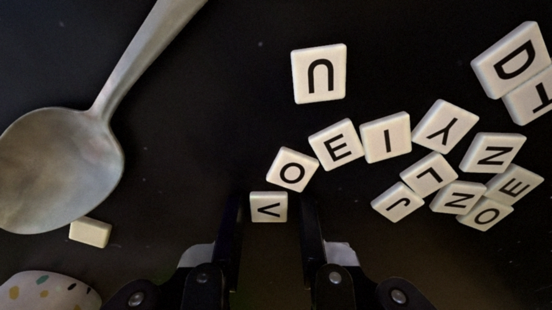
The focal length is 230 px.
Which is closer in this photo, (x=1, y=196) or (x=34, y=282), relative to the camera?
(x=1, y=196)

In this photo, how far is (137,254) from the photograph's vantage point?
0.142 meters

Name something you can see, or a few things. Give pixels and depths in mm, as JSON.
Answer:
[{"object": "silver spoon", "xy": [44, 152], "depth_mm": 96}]

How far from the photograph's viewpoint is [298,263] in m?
0.146

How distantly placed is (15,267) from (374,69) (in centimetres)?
23.9

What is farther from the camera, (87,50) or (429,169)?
(429,169)

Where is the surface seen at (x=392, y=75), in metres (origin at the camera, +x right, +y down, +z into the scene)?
(0.043, -0.029, 0.085)

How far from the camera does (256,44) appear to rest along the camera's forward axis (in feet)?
0.260

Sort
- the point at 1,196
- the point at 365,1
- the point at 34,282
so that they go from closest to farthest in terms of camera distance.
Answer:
the point at 365,1, the point at 1,196, the point at 34,282

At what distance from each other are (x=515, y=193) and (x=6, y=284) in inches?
11.44

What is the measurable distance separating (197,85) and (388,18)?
0.070m

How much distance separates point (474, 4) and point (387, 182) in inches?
2.87

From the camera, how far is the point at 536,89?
83 millimetres

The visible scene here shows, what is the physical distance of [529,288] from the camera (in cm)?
16.1

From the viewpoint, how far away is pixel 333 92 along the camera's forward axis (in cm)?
8.4

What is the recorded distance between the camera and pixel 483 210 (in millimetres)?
115

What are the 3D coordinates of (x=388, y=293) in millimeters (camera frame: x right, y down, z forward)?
(34, 42, 70)

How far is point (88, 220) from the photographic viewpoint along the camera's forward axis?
122mm
